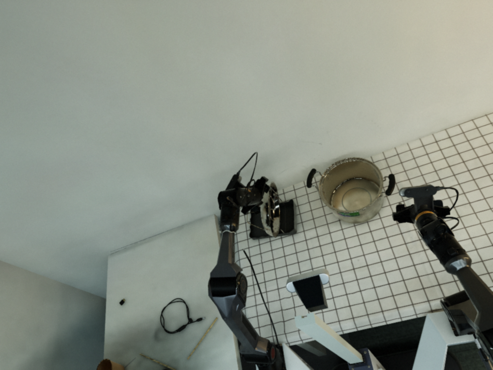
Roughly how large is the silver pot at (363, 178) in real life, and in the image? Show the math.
Actual span ≈ 24.2 cm
Edge pixels: (323, 172), (382, 206)
Span in pixels = √((382 - 323)² + (206 - 172)²) = 68 px
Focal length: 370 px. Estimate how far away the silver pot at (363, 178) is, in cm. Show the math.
Depth = focal length × actual span / span in pixels = 370 × 24.2 / 68 = 131.7 cm
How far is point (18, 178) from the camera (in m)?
1.33
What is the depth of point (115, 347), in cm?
155.9
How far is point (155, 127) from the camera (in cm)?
122.1
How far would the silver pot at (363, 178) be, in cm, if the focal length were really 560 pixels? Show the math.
Depth = focal length × actual span / span in pixels = 560 × 24.2 / 68 = 199.3 cm
